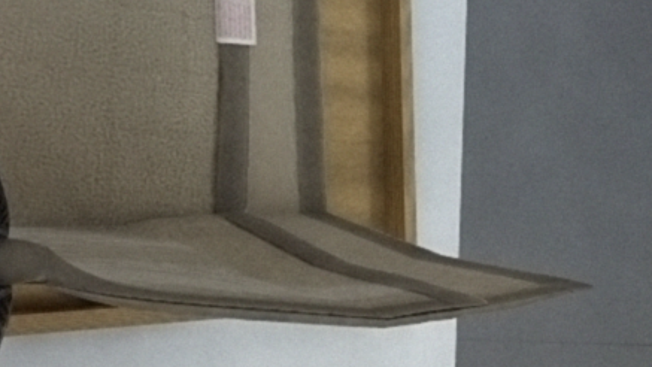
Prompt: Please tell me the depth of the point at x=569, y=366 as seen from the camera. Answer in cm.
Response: Approx. 177 cm

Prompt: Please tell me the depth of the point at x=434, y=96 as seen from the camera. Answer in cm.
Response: Approx. 53 cm

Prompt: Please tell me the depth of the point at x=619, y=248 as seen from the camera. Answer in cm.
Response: Approx. 188 cm

